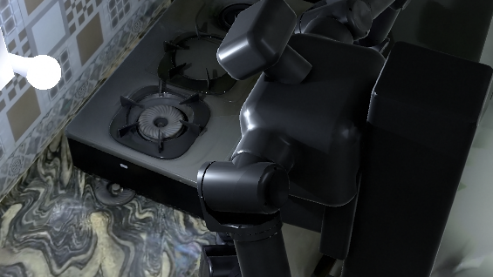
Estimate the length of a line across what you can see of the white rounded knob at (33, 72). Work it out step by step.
Physical size: about 4.9 cm
Opposite edges: (33, 86), (34, 57)
Size in pixels = sqrt((34 - 33)^2 + (86 - 57)^2) = 29 px
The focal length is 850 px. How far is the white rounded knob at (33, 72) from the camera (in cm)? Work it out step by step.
Distance = focal length * physical size / size in pixels = 850 * 4.9 / 29 = 143.6 cm
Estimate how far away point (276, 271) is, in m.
1.45
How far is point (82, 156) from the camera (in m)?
2.12
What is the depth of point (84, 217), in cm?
210.8
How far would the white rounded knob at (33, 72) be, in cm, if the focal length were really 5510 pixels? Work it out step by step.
Distance = focal length * physical size / size in pixels = 5510 * 4.9 / 29 = 931.0 cm
